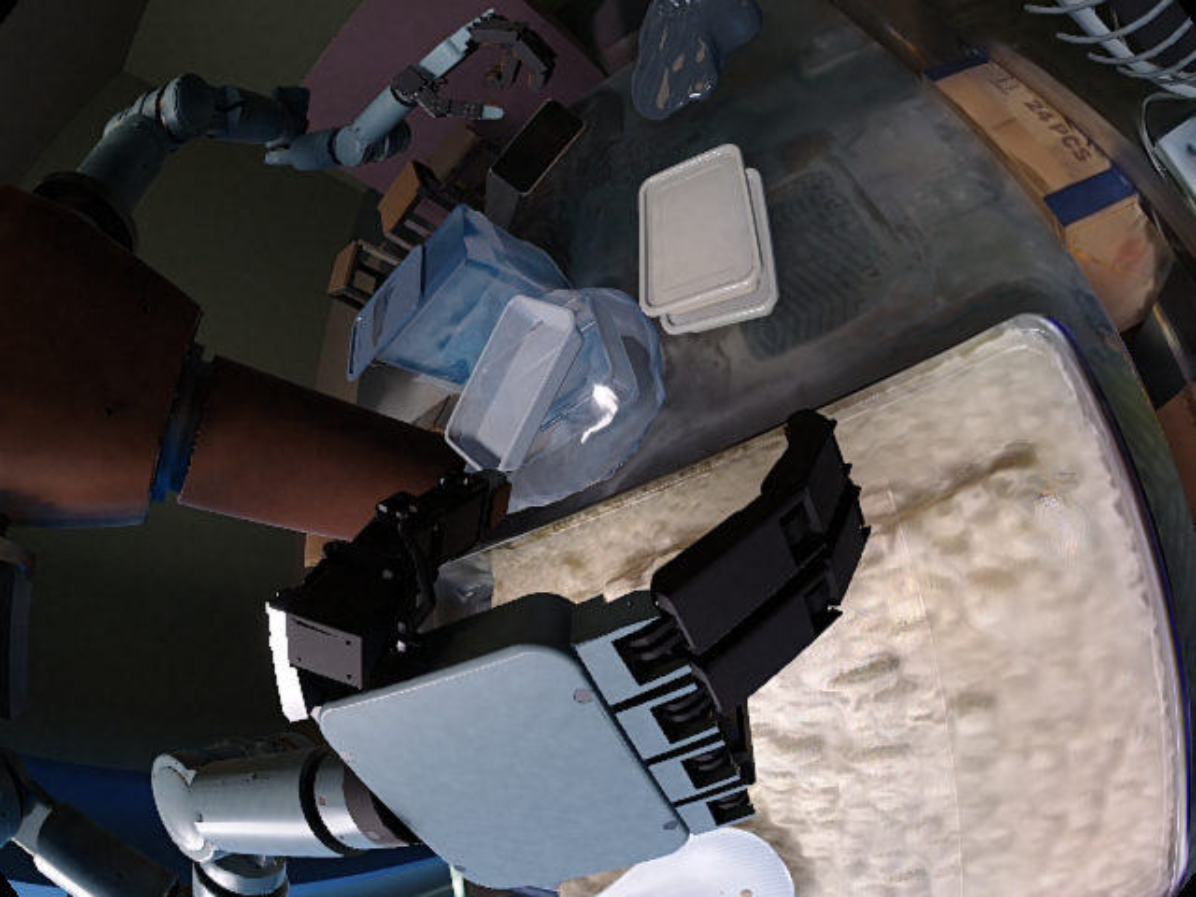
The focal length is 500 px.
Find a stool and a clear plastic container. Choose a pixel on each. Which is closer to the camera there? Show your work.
Stool: pixel (395, 212), depth ~ 134.5 cm
Clear plastic container: pixel (499, 397), depth ~ 46.8 cm
Comparison: 46.8 < 134.5
Answer: clear plastic container
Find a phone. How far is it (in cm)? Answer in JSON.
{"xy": [537, 156], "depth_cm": 63.4}
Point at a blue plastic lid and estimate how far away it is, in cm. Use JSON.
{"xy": [404, 303], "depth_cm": 48.5}
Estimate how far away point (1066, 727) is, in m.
0.149
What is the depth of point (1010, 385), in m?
0.218
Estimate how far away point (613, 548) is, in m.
0.355
